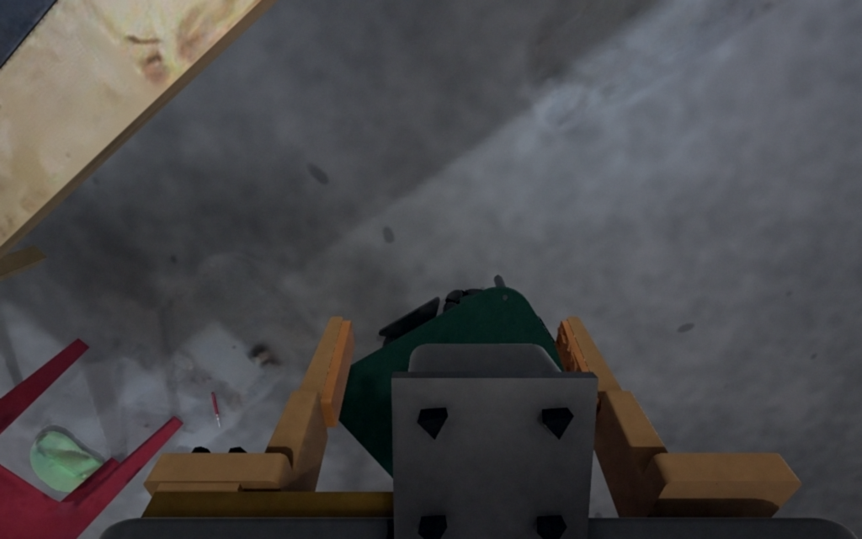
1. How far sideways must you move the gripper to be aligned with pixel (122, 67) (centimeters)? Tell me briefly.
Around 19.9 cm left.
2. How far do the arm's fingertips sit from pixel (83, 162) (centimeters)? Tell me briefly.
The gap is 29.0 cm.
3. Quick one: lateral offset from the jaws to pixel (13, 61) (centimeters)? Tell me briefly.
Something like 26.6 cm left.
4. how far in front of the tool tip is pixel (122, 67), along the approach
Measure in centimeters. Tell me briefly.
Roughly 17.0 cm.
